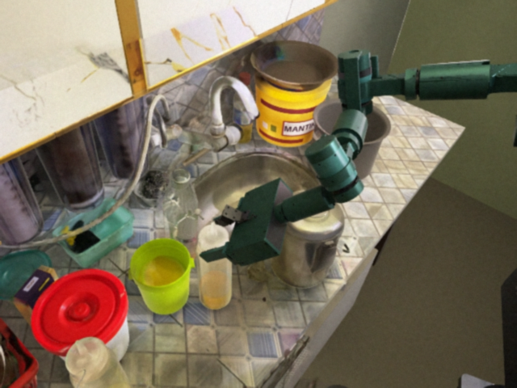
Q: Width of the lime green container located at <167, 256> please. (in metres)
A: ~0.123 m.
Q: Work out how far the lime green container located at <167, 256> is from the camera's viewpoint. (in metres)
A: ~0.908 m.
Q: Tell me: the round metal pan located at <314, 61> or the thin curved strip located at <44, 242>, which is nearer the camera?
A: The thin curved strip.
